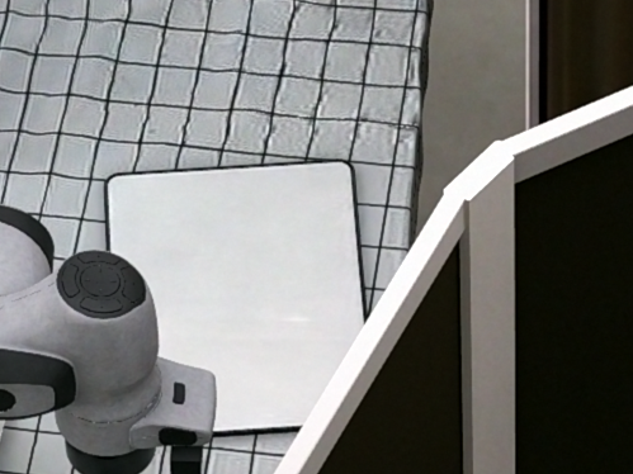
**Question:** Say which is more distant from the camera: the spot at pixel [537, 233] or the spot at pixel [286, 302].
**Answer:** The spot at pixel [286, 302].

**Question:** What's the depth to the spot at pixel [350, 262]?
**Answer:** 14.3 feet.

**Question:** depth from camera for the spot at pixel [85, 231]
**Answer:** 14.5 feet.

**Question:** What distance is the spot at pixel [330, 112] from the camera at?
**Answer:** 14.7 feet.

